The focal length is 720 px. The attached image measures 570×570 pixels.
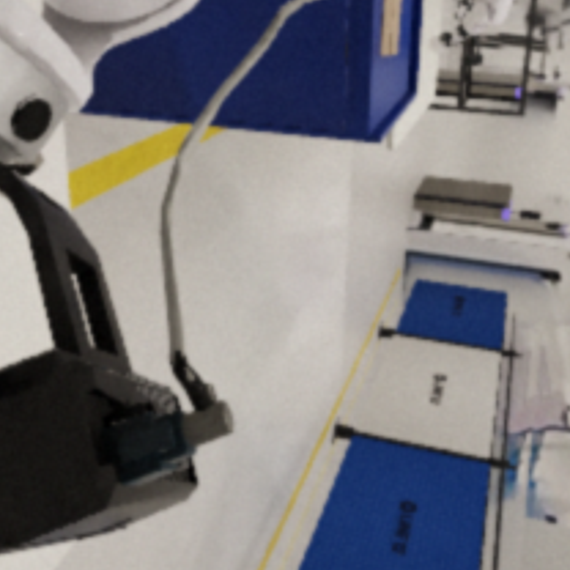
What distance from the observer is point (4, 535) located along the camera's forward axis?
162mm

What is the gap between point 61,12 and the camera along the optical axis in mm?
254

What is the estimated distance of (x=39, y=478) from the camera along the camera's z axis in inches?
6.40

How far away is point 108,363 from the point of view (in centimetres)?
20.1

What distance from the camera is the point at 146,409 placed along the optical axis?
0.562 feet

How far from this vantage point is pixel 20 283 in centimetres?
60.8

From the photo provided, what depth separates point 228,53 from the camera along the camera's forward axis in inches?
49.56

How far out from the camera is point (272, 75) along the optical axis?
1.250 m
